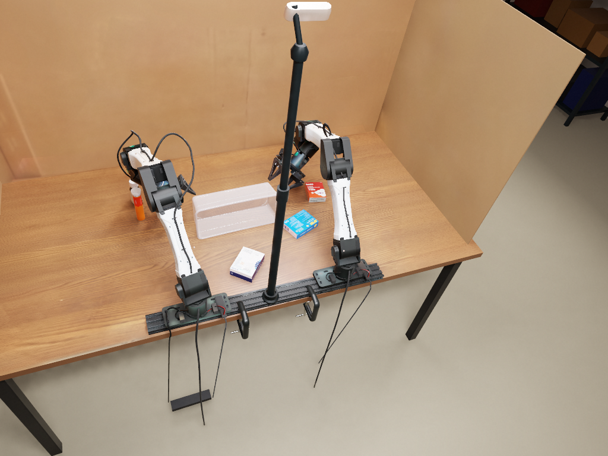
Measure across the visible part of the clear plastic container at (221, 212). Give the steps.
Actual size ~ 15.4 cm
Opposite edges: (231, 188), (239, 230)
Size in the image = sqrt((239 - 231)**2 + (230 - 188)**2) = 43 px
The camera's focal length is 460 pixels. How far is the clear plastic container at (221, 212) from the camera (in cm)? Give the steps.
Distance = focal length * actual size / size in the image = 460 * 15.4 / 43 = 164.7 cm
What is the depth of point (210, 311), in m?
1.390
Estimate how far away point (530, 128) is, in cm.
141.8
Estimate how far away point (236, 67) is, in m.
1.700
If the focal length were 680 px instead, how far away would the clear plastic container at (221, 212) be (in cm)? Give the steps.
Distance = focal length * actual size / size in the image = 680 * 15.4 / 43 = 243.5 cm
